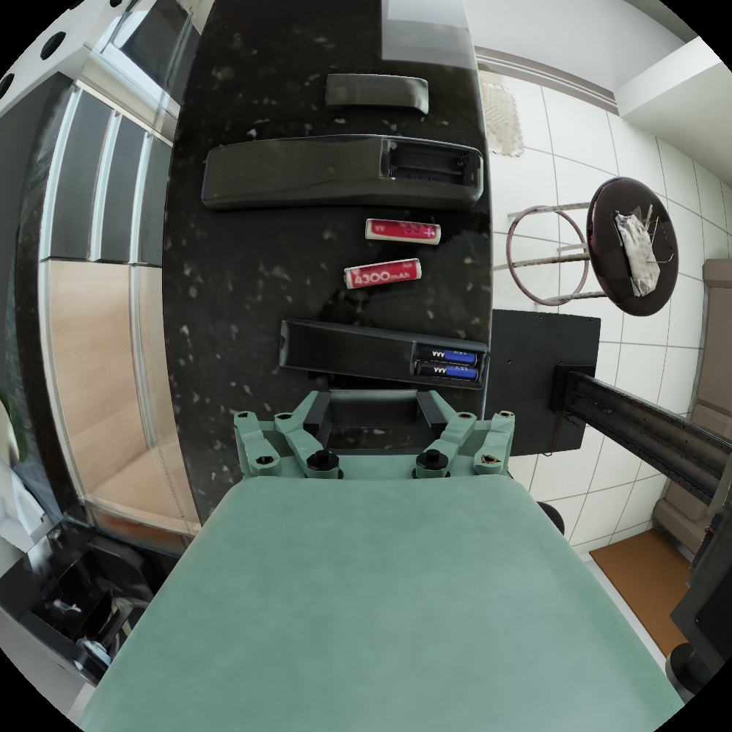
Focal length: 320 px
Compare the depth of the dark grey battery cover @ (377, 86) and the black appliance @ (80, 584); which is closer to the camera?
the dark grey battery cover
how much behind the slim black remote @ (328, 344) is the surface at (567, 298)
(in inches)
32.2 in
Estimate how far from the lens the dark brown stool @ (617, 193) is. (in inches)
21.9 in
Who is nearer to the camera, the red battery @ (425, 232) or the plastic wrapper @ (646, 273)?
the red battery
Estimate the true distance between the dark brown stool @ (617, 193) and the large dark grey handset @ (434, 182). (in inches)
30.8 in
